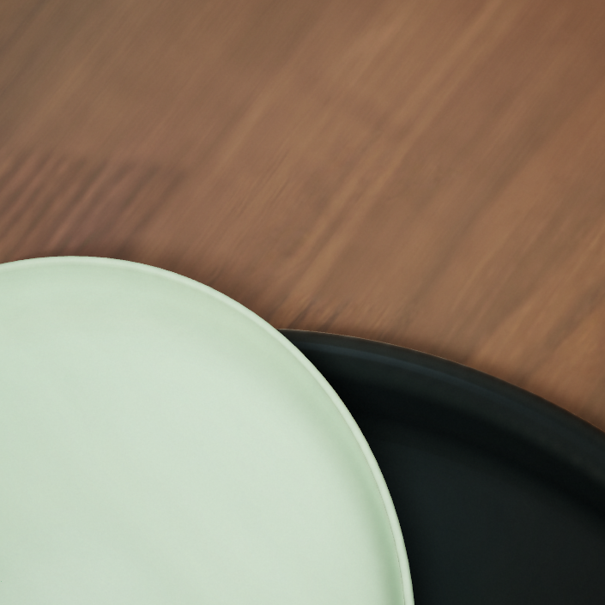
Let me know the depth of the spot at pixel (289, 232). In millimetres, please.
535

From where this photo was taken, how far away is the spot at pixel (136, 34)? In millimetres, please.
582

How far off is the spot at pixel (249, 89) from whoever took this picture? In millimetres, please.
558

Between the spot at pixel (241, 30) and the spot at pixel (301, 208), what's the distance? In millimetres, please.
60

